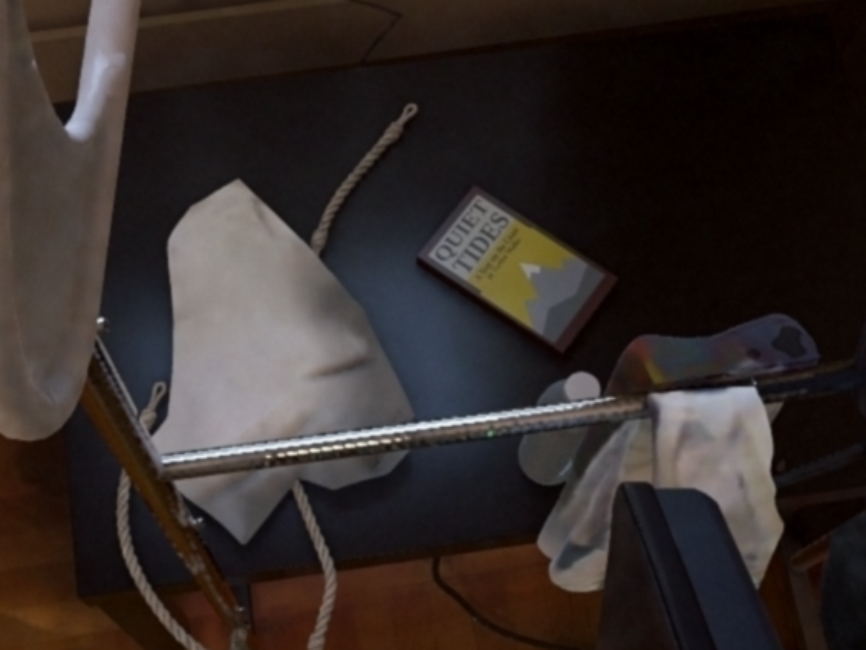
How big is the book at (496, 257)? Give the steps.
Real size ~ 18.4 cm
Edges: (443, 222), (589, 319)
Size in pixels = sqrt((589 - 443)**2 + (319 - 222)**2) = 175 px
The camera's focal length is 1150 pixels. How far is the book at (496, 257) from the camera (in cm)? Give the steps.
Depth = focal length * real size / size in pixels = 1150 * 18.4 / 175 = 120.9 cm
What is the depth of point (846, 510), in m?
1.36
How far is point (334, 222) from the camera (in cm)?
123.5
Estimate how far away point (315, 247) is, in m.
1.21
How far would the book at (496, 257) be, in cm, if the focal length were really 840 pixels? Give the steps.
Depth = focal length * real size / size in pixels = 840 * 18.4 / 175 = 88.3 cm
